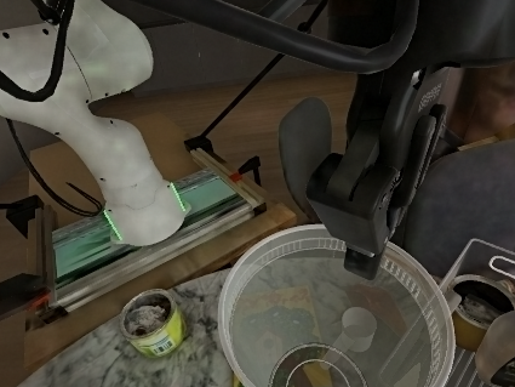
The vector from the plastic cup at pixel x=295, y=283 to the bottle at pixel x=504, y=342 has a length of 258 millimeters.
The real-world width of the round container at pixel x=131, y=314 is close to 103 millimeters.
The bottle at pixel x=504, y=342 lies at roughly 295 millimeters from the camera.
